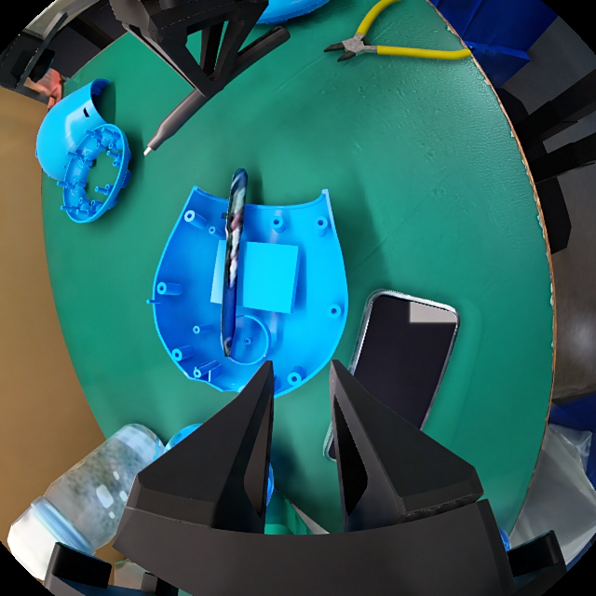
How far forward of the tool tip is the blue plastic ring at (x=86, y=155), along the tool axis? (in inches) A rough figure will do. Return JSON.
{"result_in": 7}

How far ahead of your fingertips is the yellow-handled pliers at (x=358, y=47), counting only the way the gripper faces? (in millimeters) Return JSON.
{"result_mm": 171}

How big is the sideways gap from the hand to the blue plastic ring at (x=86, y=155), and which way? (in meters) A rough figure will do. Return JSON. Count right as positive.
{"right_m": -0.25}

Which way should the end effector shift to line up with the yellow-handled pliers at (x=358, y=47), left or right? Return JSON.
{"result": "right"}

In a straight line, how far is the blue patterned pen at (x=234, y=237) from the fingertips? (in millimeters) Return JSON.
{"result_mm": 114}

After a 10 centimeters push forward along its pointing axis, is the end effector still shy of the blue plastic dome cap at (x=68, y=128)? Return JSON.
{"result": true}

